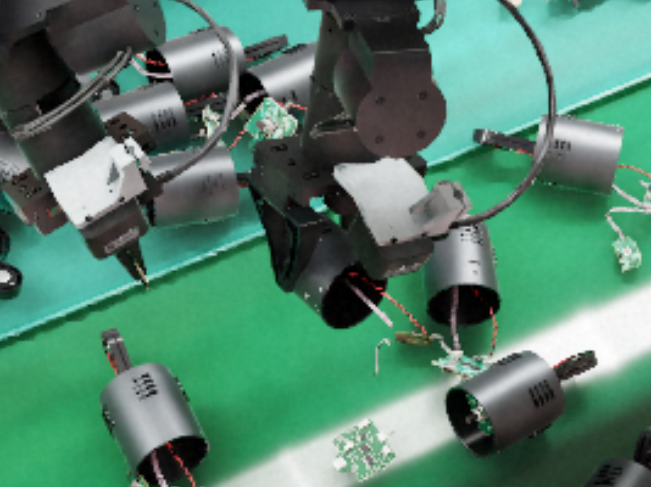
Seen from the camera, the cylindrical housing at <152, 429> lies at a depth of 121cm.
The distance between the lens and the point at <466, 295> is 136cm.
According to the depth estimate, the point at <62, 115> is 115cm from the camera.
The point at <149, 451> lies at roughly 120cm from the camera.
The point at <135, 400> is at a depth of 122cm.
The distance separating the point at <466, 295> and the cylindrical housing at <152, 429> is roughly 28cm.
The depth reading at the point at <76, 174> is 117cm.
